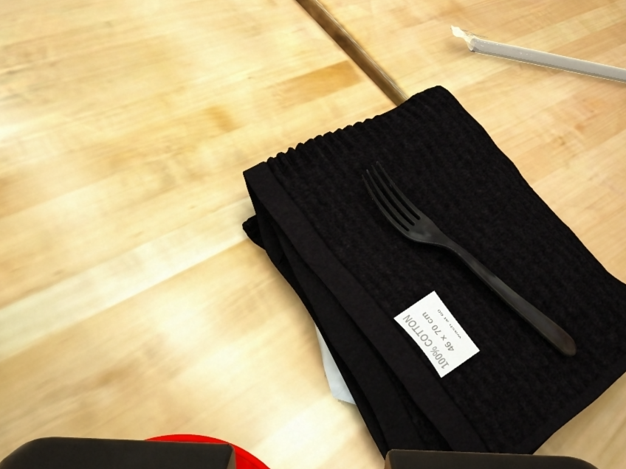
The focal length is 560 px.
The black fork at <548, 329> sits 319 mm from the camera.
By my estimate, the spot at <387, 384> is 299 mm from the camera.
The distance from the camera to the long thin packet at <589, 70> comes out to 524 mm.
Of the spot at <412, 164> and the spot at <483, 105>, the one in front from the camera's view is the spot at <412, 164>.
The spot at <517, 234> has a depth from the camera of 347 mm.
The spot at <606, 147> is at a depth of 484 mm.
